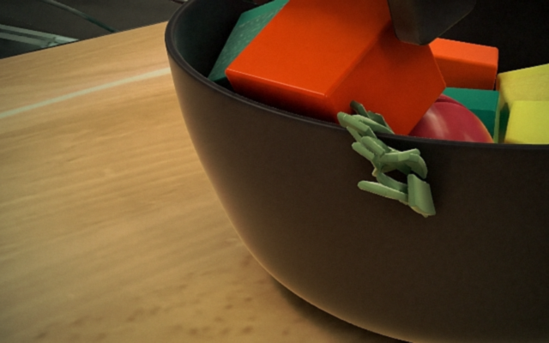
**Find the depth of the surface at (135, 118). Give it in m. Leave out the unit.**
0.468

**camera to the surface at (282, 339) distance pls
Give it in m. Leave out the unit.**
0.326

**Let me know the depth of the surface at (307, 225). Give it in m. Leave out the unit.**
0.299

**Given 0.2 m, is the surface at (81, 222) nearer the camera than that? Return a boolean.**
False

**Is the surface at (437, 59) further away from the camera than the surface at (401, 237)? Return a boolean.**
True

